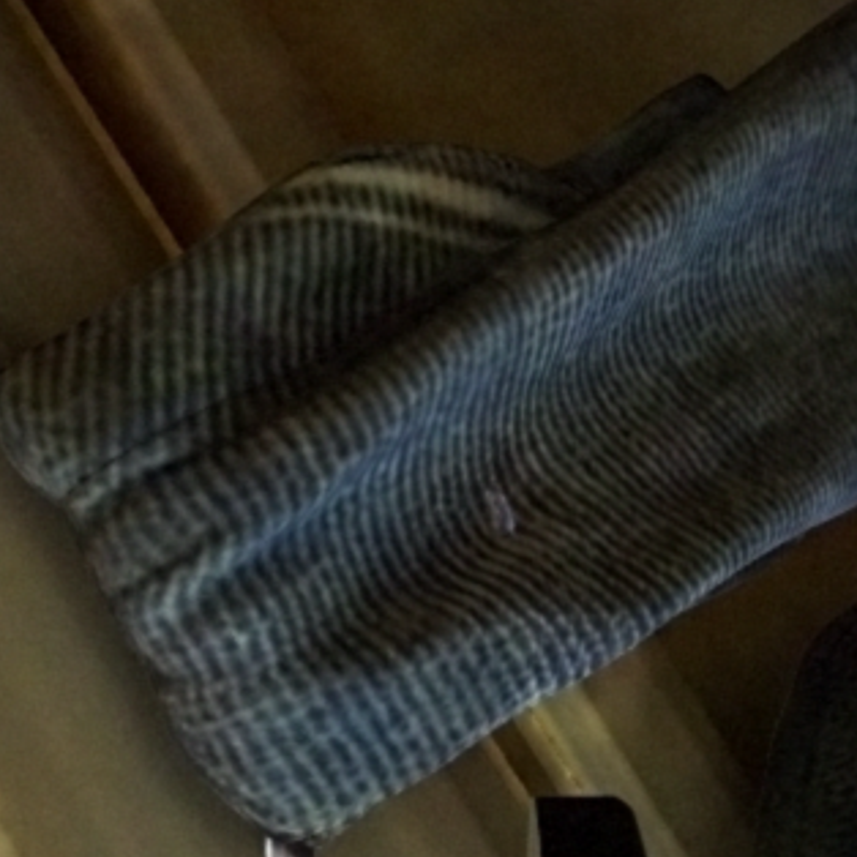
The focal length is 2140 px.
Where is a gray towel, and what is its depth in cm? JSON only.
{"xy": [364, 601], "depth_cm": 40.5}
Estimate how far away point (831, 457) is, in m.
0.486
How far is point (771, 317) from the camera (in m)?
0.511
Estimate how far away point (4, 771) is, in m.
0.379
